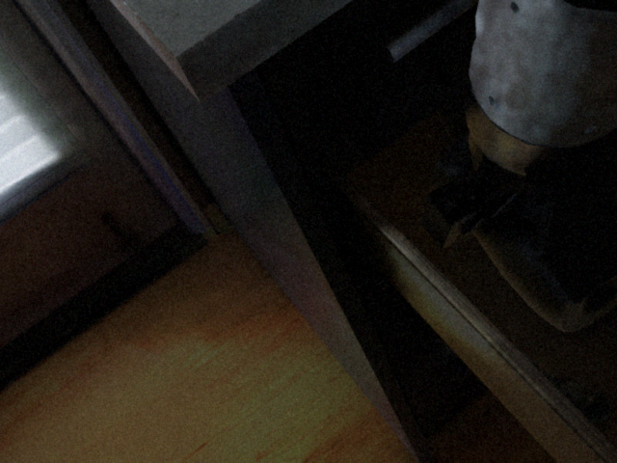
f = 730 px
The spot at pixel x=282, y=143 nearer to the lens than the spot at pixel x=178, y=388? Answer in JSON.
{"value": true}
Is the spot at pixel x=281, y=47 less than 20 cm out from the lens? Answer in JSON.
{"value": false}
The spot at pixel x=146, y=178 and the spot at pixel x=528, y=388: which one is nearer to the camera? Answer in JSON.
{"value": "spot at pixel x=528, y=388"}
How far does the camera sit from the spot at pixel x=272, y=87? I need it in cm. Answer in JSON.
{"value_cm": 46.3}
the camera and the spot at pixel x=178, y=10 less than 30 cm apart? Answer in JSON.
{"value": false}
